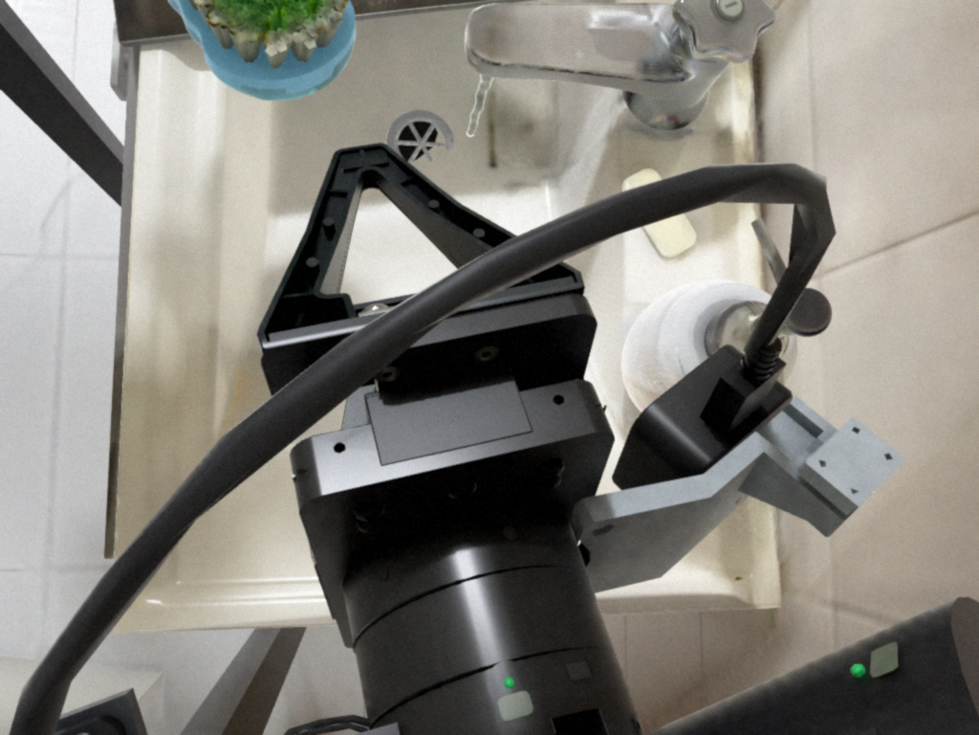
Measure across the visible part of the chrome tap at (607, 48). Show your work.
Actual span ~ 12.8 cm
Endpoints: (477, 7), (715, 82)
Apparent span = sqrt((715 - 477)**2 + (82 - 7)**2) = 250 px
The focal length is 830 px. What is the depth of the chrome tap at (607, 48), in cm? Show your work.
Distance from the camera = focal length * actual span / apparent span = 830 * 12.8 / 250 = 42.5 cm
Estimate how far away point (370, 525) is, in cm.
16.8
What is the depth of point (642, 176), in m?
0.465
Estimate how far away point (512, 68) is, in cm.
41.4
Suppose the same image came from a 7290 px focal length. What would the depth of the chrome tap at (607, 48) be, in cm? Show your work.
Distance from the camera = focal length * actual span / apparent span = 7290 * 12.8 / 250 = 373.2 cm
